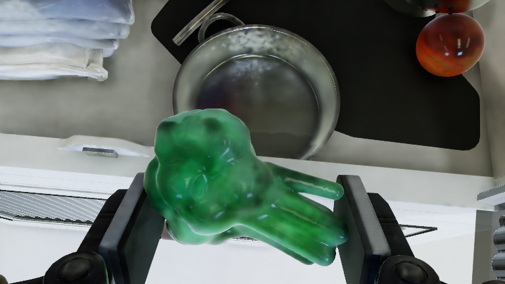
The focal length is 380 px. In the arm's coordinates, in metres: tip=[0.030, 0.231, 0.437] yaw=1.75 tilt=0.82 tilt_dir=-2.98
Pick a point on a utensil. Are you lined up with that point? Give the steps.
Utensil: at (192, 27)
Spot straight below the gripper: (243, 254)
Error right in the picture ≈ -0.033 m
Error up in the picture ≈ 0.115 m
Picture right, in the arm's axes = (cos(yaw), sin(yaw)) = (cos(1.75), sin(1.75)) = (-0.178, 0.984)
Picture up, in the arm's axes = (-sin(yaw), cos(yaw)) = (-0.984, -0.178)
Move = error right × picture right + error up × picture up = -0.033 × (-0.178, 0.984) + 0.115 × (-0.984, -0.178) = (-0.107, -0.053) m
Goal = tip + move = (0.030, 0.231) + (-0.107, -0.053) = (-0.077, 0.178) m
Distance to move = √((-0.107)² + (-0.053)²) = 0.119 m
Lined up (within 0.02 m)? 0.119 ≥ 0.02, so no
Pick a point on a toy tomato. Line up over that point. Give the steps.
Toy tomato: at (461, 34)
Spot straight below the gripper: (243, 254)
Error right in the picture ≈ 0.122 m
Error up in the picture ≈ 0.103 m
Picture right, in the arm's axes = (cos(yaw), sin(yaw)) = (cos(1.75), sin(1.75)) = (-0.178, 0.984)
Picture up, in the arm's axes = (-sin(yaw), cos(yaw)) = (-0.984, -0.178)
Move = error right × picture right + error up × picture up = 0.122 × (-0.178, 0.984) + 0.103 × (-0.984, -0.178) = (-0.123, 0.102) m
Goal = tip + move = (0.030, 0.231) + (-0.123, 0.102) = (-0.093, 0.333) m
Distance to move = √((-0.123)² + 0.102²) = 0.160 m
Lined up already (within 0.02 m)? 0.160 ≥ 0.02, so no
